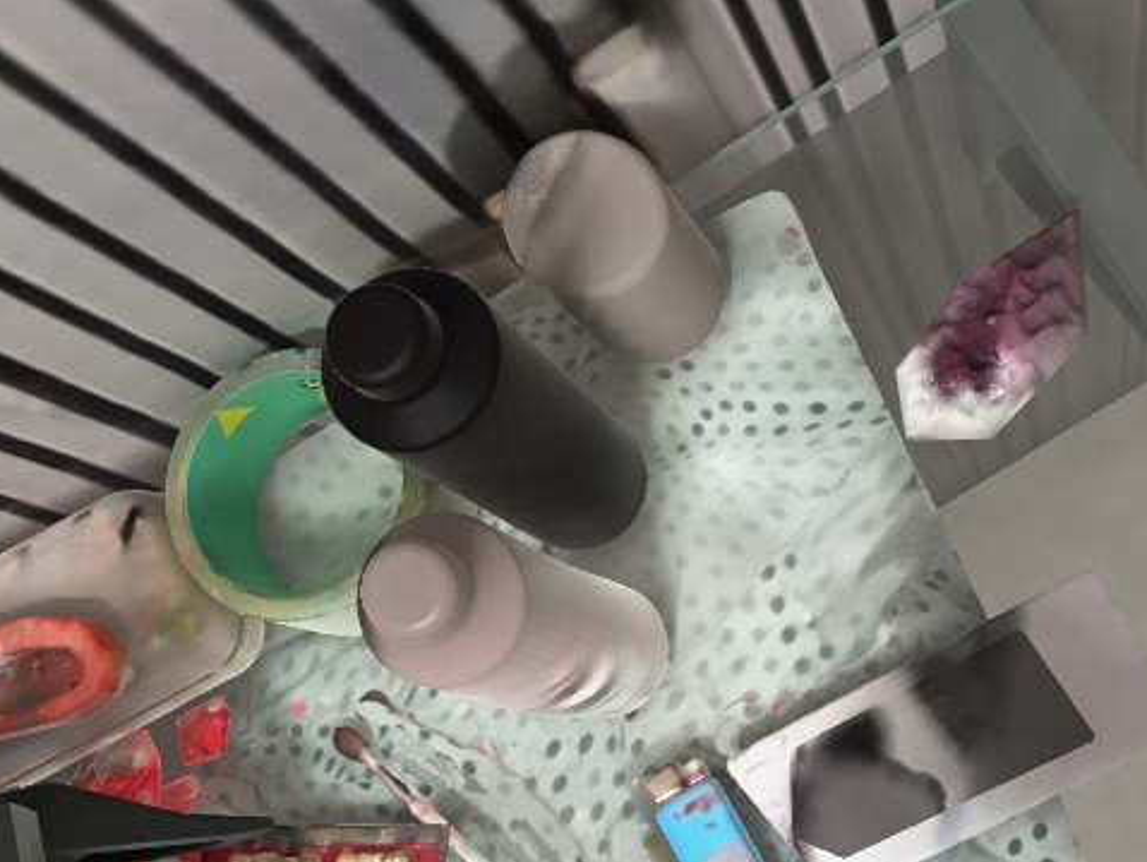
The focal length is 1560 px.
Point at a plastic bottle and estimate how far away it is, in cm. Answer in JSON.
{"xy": [464, 575], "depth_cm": 37.3}
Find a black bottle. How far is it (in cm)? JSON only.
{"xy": [385, 342], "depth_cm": 35.9}
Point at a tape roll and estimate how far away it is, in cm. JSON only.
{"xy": [257, 423], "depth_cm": 52.9}
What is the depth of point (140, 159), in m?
0.41
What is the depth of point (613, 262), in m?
0.46
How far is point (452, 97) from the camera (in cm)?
45.5
